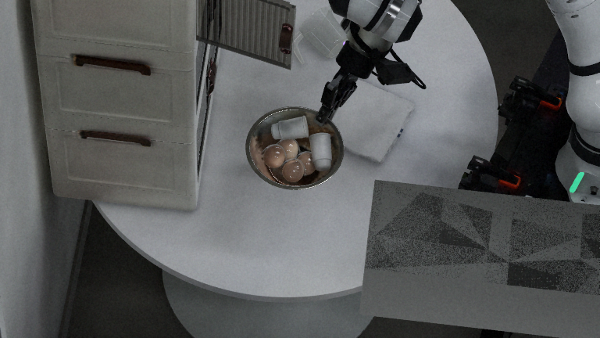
Say the depth of the grey cylindrical container seen at x=320, y=144. Use cm. Just the number.
=> 446
What's the distance to pixel x=233, y=142 from the camera position in cm? Just the number.
=> 476
Let me know the depth of the small capped container seen at x=294, y=126. Use cm. Just the number.
=> 447
